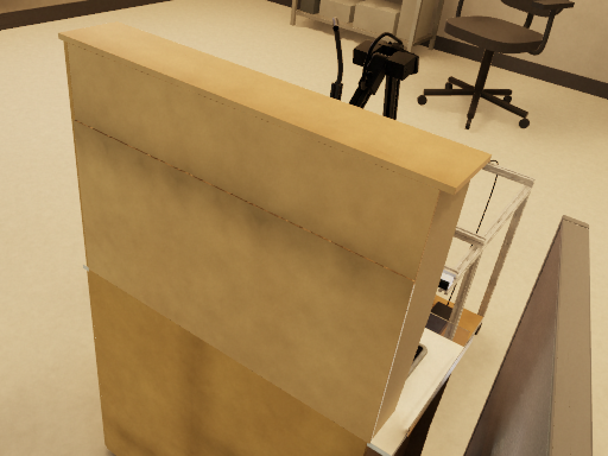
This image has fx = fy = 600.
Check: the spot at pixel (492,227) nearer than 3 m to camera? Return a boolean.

true

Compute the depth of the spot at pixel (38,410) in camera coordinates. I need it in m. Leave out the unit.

1.48

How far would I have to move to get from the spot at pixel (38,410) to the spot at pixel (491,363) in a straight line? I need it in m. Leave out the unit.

1.25

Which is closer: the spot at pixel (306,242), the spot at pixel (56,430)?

spot at pixel (306,242)

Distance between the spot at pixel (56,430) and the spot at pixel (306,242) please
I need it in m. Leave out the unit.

1.00

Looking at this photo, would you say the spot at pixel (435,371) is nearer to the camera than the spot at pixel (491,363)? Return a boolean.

true

